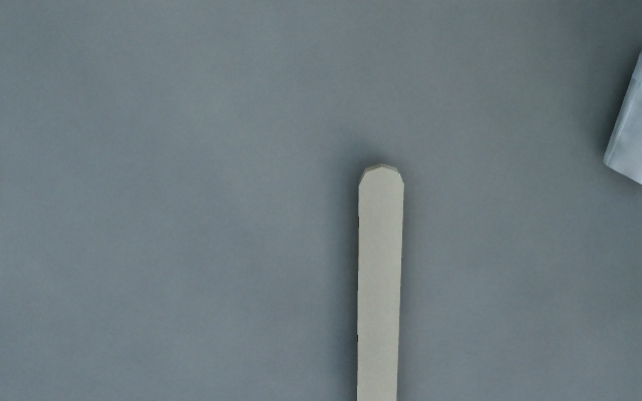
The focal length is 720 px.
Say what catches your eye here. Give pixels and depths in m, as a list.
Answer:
- wooden stick [372, 297]: 0.099 m

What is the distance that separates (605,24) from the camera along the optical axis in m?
0.087

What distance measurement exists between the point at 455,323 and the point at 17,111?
2.58 inches

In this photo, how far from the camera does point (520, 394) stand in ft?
0.355

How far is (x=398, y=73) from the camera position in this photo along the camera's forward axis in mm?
89

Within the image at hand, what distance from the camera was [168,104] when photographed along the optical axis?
91 mm

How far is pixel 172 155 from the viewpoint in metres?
0.094

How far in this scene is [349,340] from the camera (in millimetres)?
105

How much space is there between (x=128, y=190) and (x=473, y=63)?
4.7 centimetres

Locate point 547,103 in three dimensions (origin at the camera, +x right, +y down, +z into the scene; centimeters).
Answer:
(2.8, -1.2, 9.1)

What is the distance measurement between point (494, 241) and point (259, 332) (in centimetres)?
3.6

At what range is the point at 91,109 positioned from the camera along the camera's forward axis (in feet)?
0.300

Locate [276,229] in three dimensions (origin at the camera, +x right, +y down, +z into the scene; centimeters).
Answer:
(-0.6, 0.4, 9.8)

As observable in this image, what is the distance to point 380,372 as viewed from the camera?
104mm
